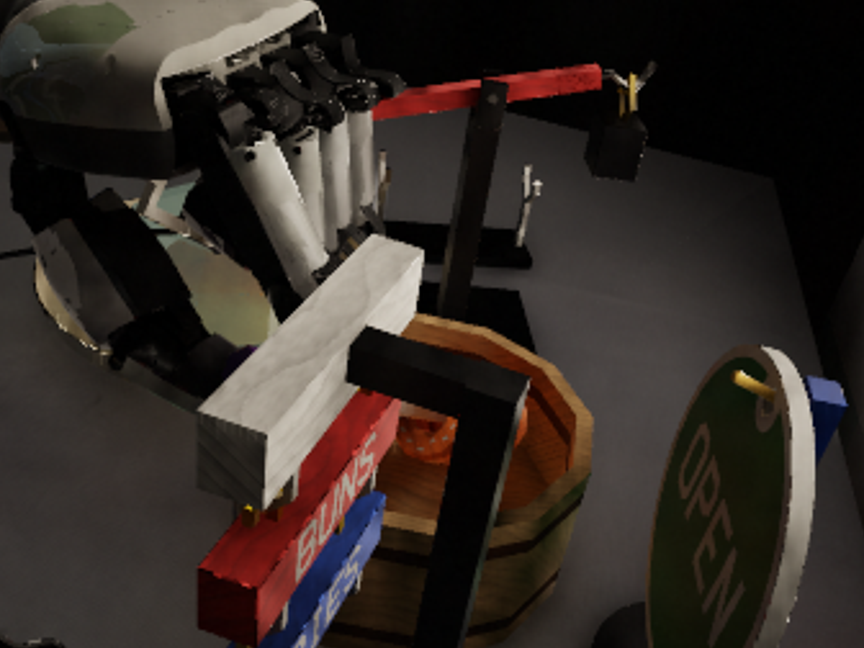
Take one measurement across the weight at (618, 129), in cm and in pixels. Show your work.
Real size ~ 5.5 cm
Endpoints: (607, 179), (632, 75)
Size in the image = sqrt((632 - 607)**2 + (179 - 75)**2) = 107 px
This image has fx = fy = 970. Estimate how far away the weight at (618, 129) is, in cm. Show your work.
Depth = focal length * real size / size in the image = 970 * 5.5 / 107 = 49.9 cm
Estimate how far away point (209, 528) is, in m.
0.428
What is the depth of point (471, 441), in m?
0.214
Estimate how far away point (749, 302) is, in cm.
71.6
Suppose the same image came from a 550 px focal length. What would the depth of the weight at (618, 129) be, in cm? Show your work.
Depth = focal length * real size / size in the image = 550 * 5.5 / 107 = 28.3 cm
